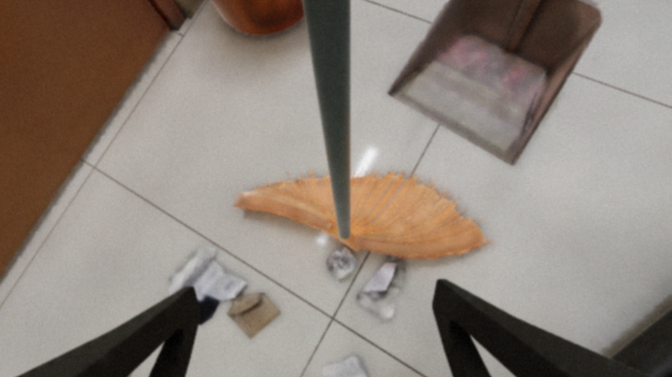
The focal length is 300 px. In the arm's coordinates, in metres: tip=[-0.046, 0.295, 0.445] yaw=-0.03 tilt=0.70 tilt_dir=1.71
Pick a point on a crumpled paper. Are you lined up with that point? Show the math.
Crumpled paper: pixel (380, 285)
Spot straight below the gripper: (352, 279)
Gap right in the image ≈ 0.047 m
Gap up in the image ≈ -0.012 m
Image right, in the arm's axes = (cos(yaw), sin(yaw)) = (cos(-0.03), sin(-0.03)) = (1.000, -0.030)
Image up, in the arm's axes = (-sin(yaw), cos(yaw)) = (0.030, 1.000)
Move = gap right × image right + gap up × image up = 0.047 × (1.000, -0.030) + (-0.012) × (0.030, 1.000) = (0.047, -0.013) m
Goal = tip + move = (-0.046, 0.295) + (0.047, -0.013) = (0.001, 0.282) m
Length of the move = √(0.047² + (-0.013)²) = 0.049 m
Lined up (within 0.02 m)? 0.049 ≥ 0.02, so no
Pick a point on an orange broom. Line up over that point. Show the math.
Orange broom: pixel (424, 226)
Spot straight below the gripper: (352, 279)
Gap right in the image ≈ 0.127 m
Gap up in the image ≈ 0.085 m
Image right, in the arm's axes = (cos(yaw), sin(yaw)) = (cos(-0.03), sin(-0.03)) = (1.000, -0.030)
Image up, in the arm's axes = (-sin(yaw), cos(yaw)) = (0.030, 1.000)
Move = gap right × image right + gap up × image up = 0.127 × (1.000, -0.030) + 0.085 × (0.030, 1.000) = (0.130, 0.081) m
Goal = tip + move = (-0.046, 0.295) + (0.130, 0.081) = (0.084, 0.376) m
Length of the move = √(0.130² + 0.081²) = 0.153 m
Lined up already (within 0.02 m)? 0.153 ≥ 0.02, so no
